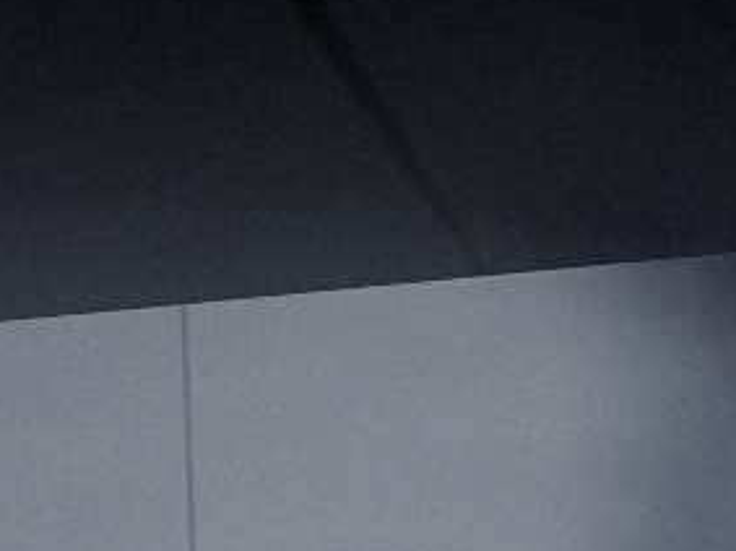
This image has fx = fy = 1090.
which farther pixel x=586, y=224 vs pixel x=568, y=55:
Pixel x=586, y=224.
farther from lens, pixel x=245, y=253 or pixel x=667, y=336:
Pixel x=667, y=336.
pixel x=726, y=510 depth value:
0.689 meters.
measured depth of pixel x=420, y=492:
0.737 meters.
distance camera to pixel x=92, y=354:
0.809 meters.
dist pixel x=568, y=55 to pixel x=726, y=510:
0.441 meters.
